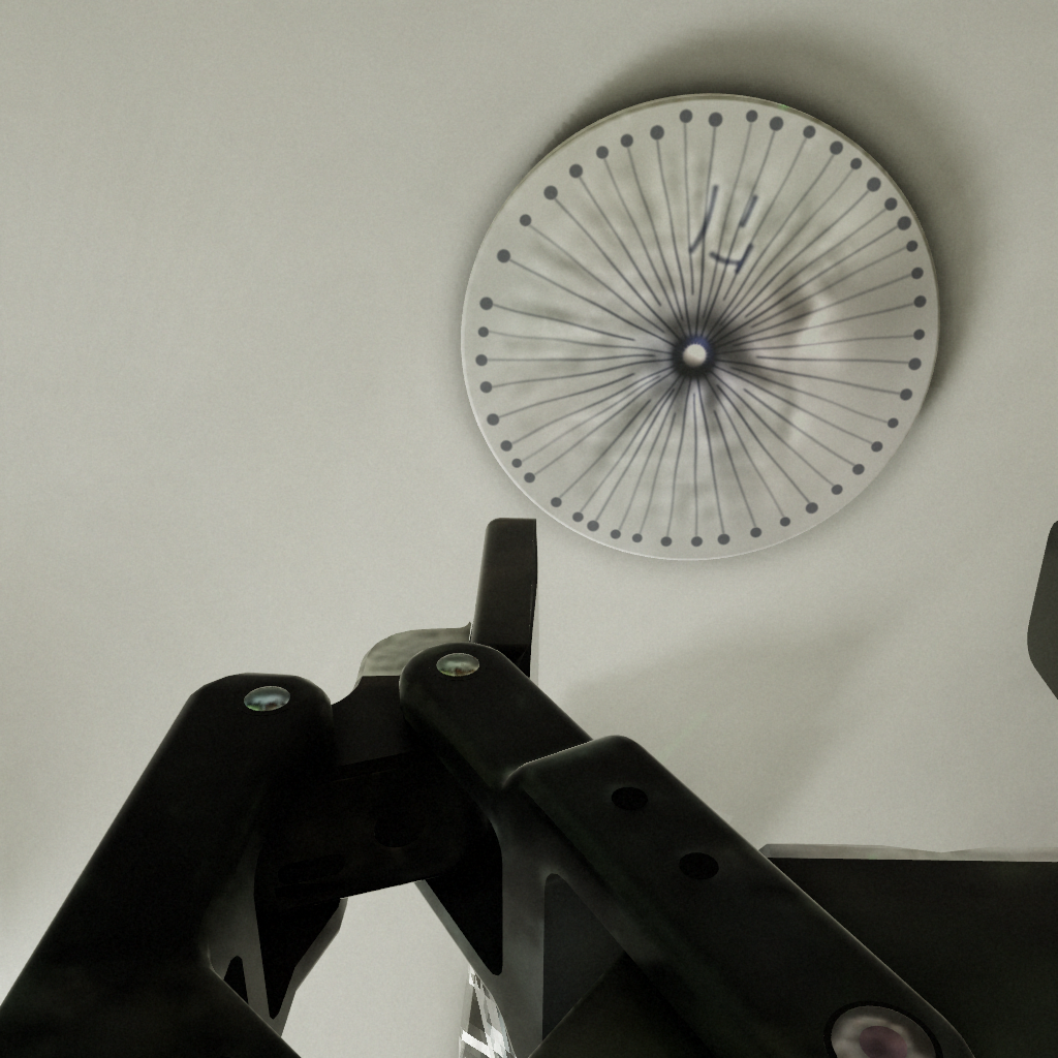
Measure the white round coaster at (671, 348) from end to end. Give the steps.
Real span ≈ 10.3 cm
Edges: (460, 326), (939, 326)
Apparent span = 939 - 460 = 479 px
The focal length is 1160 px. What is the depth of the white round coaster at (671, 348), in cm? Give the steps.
Distance = focal length · real span / apparent span = 1160 · 10.3 / 479 = 24.9 cm
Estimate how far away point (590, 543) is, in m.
0.282
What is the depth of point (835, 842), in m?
0.318
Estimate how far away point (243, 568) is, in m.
0.288
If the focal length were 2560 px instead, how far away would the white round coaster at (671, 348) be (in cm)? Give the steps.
Distance = focal length · real span / apparent span = 2560 · 10.3 / 479 = 55.0 cm
